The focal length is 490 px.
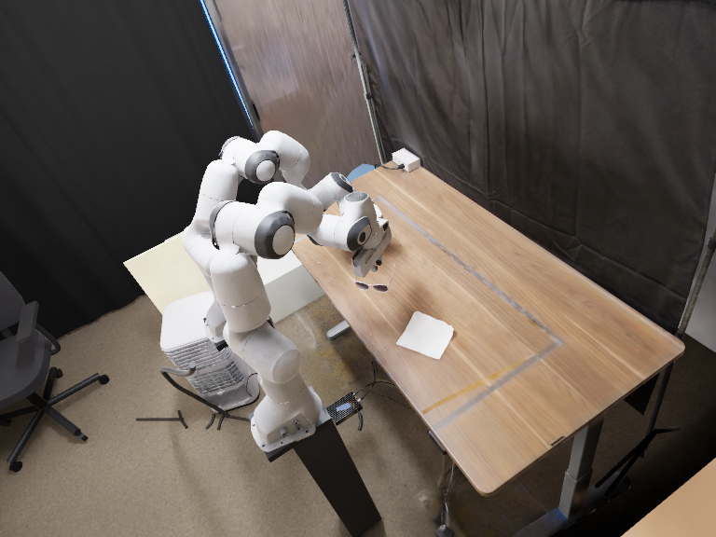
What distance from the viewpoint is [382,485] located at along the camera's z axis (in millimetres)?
2172

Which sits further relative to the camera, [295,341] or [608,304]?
[295,341]

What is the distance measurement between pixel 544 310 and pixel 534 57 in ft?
2.528

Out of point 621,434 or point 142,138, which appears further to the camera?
point 142,138

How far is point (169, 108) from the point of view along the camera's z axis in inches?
112.30

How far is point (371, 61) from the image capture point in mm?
2186

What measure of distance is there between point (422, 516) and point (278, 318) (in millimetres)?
1410

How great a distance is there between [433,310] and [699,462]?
1.309 meters

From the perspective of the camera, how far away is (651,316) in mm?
1529

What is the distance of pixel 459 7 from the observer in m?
1.565

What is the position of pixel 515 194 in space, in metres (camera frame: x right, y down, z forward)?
(0.572, -0.270, 1.786)

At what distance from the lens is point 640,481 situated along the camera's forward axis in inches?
77.33

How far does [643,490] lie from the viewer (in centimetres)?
193.9

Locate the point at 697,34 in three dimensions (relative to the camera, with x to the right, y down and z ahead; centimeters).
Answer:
(71.5, -49.3, 103.2)

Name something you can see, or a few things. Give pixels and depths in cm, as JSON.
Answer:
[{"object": "white paper", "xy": [419, 334], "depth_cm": 162.5}, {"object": "white box", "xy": [413, 160], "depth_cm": 227.7}]

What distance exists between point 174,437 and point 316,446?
1.387m

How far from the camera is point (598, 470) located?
202.6cm

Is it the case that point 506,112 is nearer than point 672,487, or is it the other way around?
point 506,112
